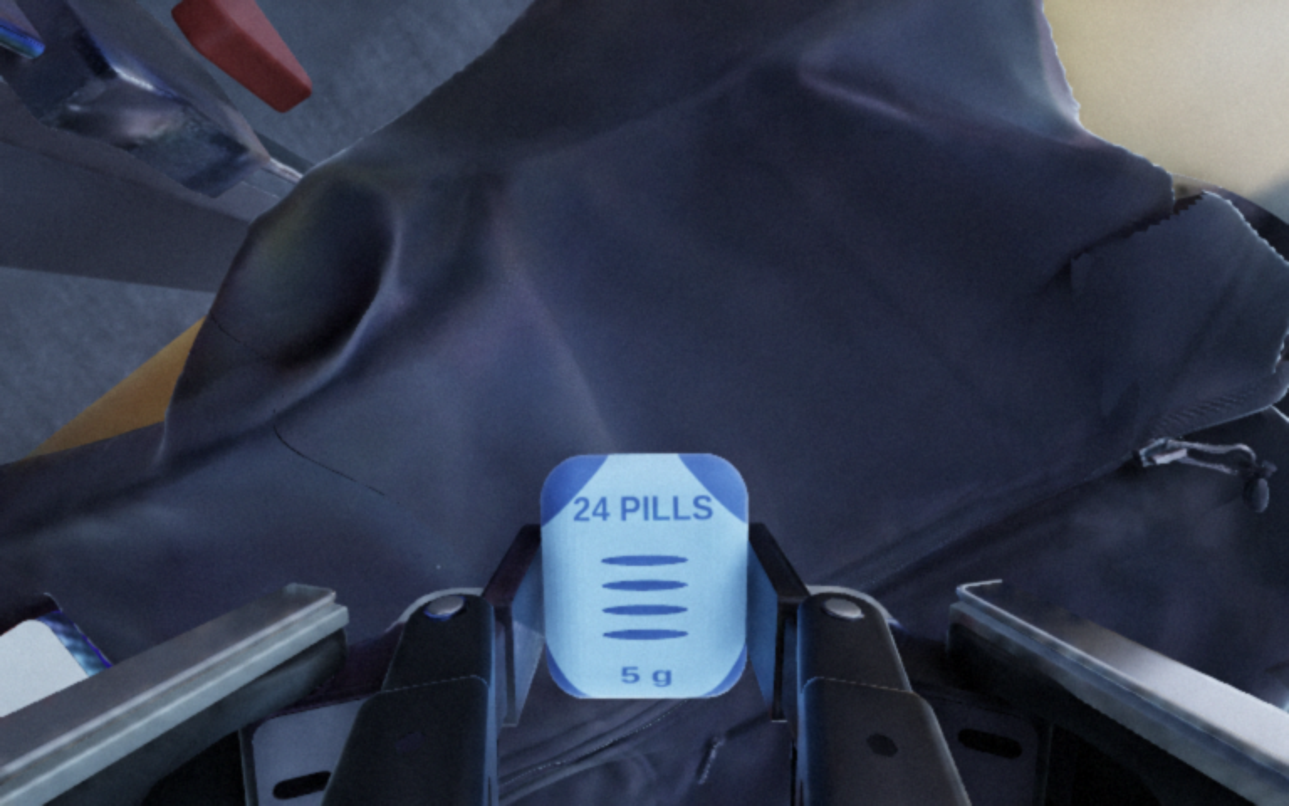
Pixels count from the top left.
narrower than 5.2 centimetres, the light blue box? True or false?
true
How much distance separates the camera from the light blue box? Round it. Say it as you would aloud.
ten centimetres
